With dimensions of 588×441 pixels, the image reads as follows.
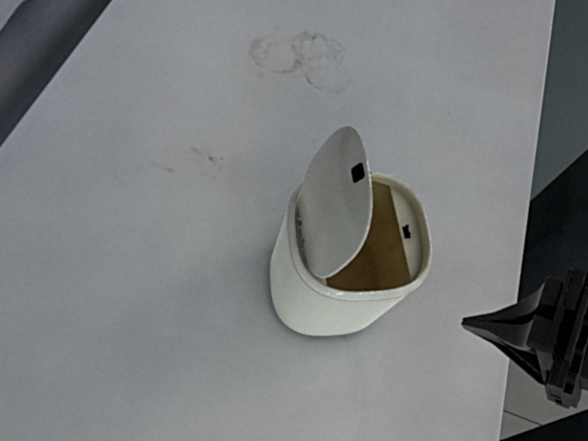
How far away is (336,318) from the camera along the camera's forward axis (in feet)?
2.092

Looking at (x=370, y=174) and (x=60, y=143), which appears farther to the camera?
(x=60, y=143)

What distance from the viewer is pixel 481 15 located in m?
1.012

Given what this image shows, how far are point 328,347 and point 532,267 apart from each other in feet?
2.350

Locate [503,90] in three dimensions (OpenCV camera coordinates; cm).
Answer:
(31.7, -19.6, 94.4)

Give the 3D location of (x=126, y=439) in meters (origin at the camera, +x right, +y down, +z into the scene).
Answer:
(-0.152, 0.200, 0.619)

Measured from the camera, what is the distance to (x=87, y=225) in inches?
27.67

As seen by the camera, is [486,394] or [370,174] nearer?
[370,174]

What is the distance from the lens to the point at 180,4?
2.866ft

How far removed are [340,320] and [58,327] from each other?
10.72 inches

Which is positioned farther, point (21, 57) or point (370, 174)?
point (21, 57)

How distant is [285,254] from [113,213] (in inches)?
8.42

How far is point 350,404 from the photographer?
0.678 m

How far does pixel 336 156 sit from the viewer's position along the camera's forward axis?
54.5 centimetres

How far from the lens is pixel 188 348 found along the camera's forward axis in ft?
2.192

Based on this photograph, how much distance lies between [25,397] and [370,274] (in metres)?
0.368

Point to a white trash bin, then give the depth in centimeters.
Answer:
(372,263), 75.0 centimeters

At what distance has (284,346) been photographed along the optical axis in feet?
2.267
